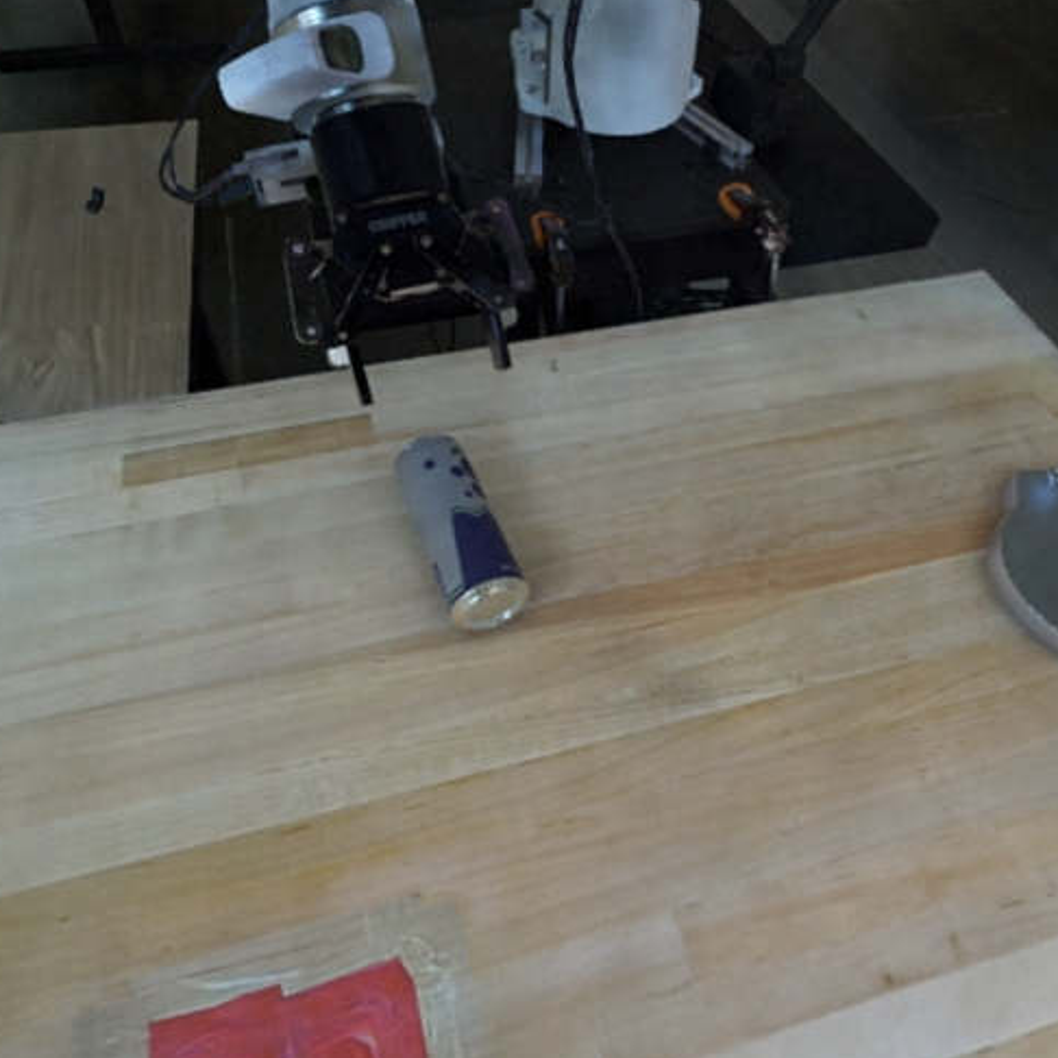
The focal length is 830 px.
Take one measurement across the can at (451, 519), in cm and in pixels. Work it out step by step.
Real span ≈ 14.2 cm
Endpoints: (414, 439), (499, 624)
Span in the image = √((499 - 414)² + (624 - 439)²) = 204 px
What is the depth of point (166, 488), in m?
0.609
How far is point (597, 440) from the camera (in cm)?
65.4
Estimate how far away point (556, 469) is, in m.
0.635
